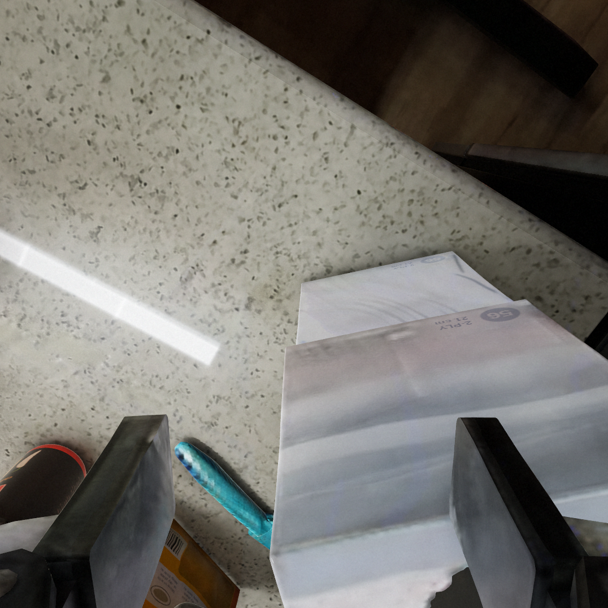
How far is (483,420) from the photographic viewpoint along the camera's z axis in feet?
0.308

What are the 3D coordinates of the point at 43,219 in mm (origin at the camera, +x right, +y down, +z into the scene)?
(-171, -55, 361)

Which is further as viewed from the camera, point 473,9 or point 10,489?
point 473,9

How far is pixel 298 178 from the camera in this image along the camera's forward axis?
0.352 meters

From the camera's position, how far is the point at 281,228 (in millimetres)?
361

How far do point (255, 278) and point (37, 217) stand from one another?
147mm

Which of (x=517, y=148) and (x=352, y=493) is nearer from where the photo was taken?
(x=352, y=493)

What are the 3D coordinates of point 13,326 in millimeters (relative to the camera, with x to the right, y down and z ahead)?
(-203, 16, 383)

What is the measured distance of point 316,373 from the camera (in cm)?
21.2

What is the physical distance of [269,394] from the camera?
39.7 centimetres

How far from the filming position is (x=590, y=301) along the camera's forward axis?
375 millimetres

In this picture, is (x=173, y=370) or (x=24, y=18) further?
(x=173, y=370)

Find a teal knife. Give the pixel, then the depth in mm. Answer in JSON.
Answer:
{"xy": [199, 465], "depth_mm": 400}

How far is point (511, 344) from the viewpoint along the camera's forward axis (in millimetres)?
199

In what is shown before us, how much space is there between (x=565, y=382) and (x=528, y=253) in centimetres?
21.9

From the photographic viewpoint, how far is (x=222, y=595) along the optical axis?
42.3cm

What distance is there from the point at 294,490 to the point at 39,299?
29.8 cm

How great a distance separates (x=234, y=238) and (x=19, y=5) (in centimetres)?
18.1
